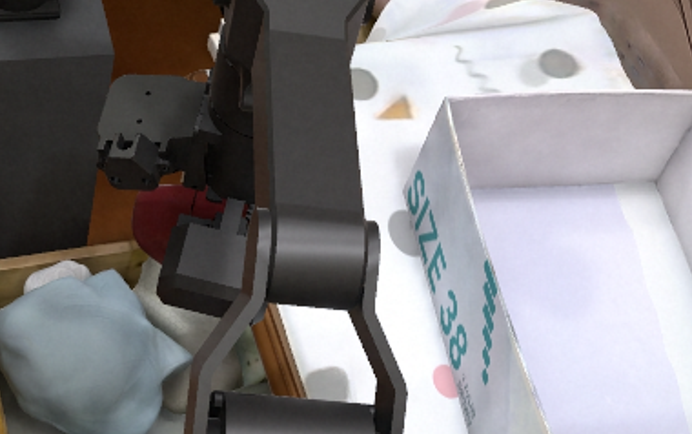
Operator: Find the distance between the large pale blue garment at column 93, row 380 and the spot at pixel column 106, row 261. (in millimetres)
Robot: 126 mm
Operator: The spot at pixel column 479, row 84 — depth? (in millimetres)
Robot: 1239 mm
Operator: What's the camera depth reading for the large pale blue garment at column 93, row 380? (in millimetres)
Robot: 1173 mm
Operator: At what distance from the camera does the white shoe box at column 561, row 272 appear? (in millimetres)
Robot: 1141 mm
